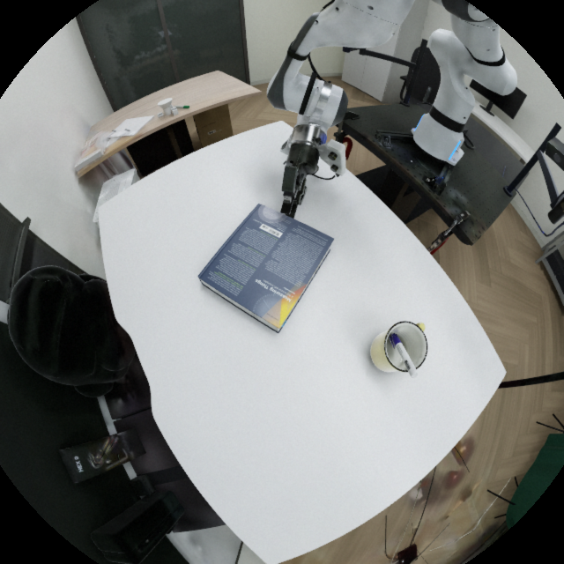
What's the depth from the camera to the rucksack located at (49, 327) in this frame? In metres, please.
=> 0.314
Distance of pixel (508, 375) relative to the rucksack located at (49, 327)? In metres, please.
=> 2.320
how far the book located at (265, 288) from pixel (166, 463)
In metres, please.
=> 0.641
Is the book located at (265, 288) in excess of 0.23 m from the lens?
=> yep
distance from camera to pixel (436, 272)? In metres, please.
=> 0.525
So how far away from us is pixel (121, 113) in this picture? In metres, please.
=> 1.139
